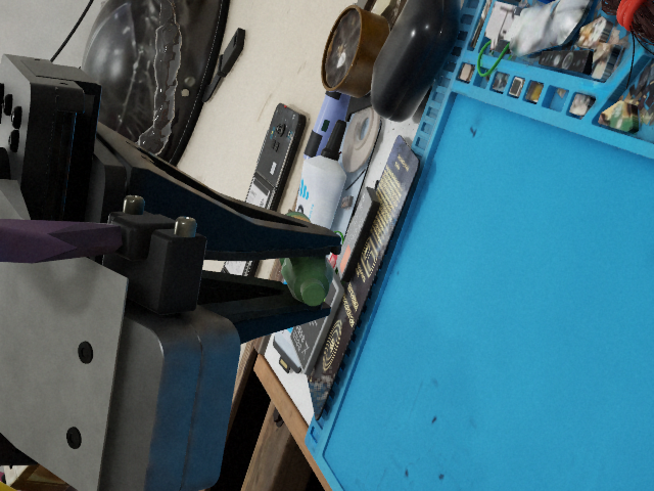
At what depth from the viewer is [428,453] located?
52.0 cm

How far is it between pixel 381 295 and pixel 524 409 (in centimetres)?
17.6

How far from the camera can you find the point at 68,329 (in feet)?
0.804

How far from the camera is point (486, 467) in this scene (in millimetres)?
469

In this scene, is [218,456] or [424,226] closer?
[218,456]

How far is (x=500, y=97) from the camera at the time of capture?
1.779ft

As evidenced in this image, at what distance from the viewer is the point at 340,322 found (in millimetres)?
657

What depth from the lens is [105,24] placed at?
1216 mm

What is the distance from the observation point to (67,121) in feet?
0.919

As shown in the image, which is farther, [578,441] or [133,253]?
[578,441]

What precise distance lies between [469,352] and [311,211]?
0.768 feet

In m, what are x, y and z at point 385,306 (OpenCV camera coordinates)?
(0.032, 0.033, 0.612)

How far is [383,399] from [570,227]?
0.165 meters

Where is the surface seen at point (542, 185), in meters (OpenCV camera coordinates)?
(0.094, -0.026, 0.491)

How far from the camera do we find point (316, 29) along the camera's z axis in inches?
34.69

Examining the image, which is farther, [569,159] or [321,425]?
[321,425]

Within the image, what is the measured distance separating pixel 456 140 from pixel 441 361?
12.3 cm
